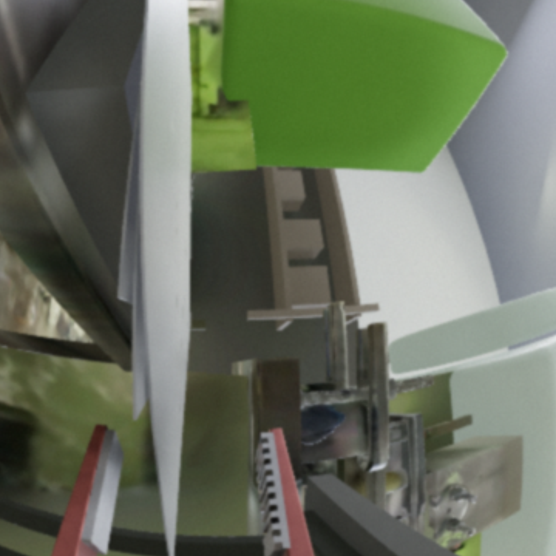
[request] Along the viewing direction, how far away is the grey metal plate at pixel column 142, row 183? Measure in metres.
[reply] About 0.067m
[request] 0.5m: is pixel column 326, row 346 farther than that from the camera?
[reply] Yes
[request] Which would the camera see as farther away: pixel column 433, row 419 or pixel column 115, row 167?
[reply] Pixel column 433, row 419
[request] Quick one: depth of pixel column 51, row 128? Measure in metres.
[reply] About 0.072m
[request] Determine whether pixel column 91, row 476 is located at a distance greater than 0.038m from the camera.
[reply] Yes
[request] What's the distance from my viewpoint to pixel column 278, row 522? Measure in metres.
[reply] About 0.081m
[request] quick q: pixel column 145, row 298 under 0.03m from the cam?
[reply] No
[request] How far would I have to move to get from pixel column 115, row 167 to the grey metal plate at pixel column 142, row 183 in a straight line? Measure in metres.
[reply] About 0.033m
